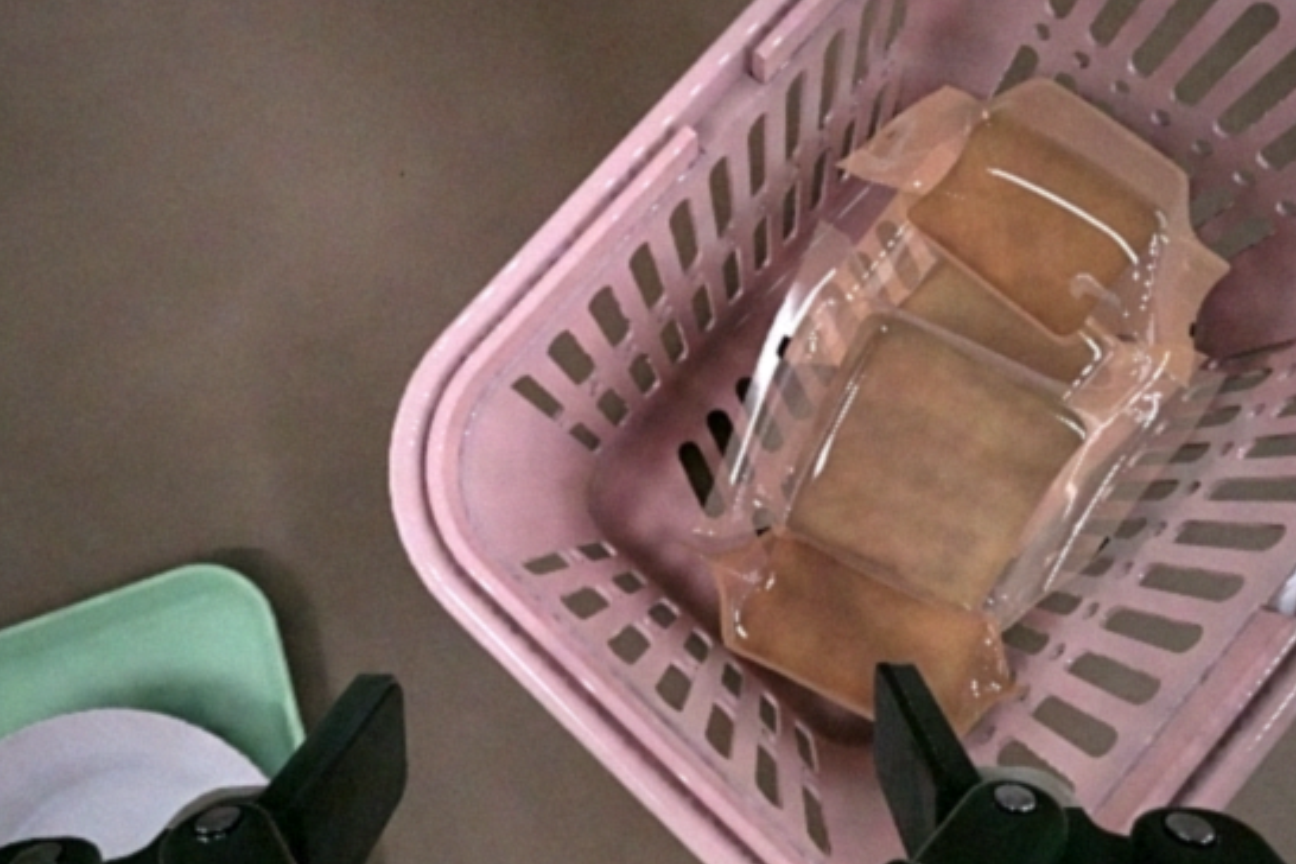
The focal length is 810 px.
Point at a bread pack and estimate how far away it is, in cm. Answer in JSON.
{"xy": [1071, 229], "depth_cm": 24.7}
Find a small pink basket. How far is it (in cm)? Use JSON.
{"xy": [454, 471], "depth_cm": 20.1}
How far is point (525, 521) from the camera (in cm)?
24.4
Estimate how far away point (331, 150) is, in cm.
37.7
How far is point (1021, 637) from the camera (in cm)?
32.5
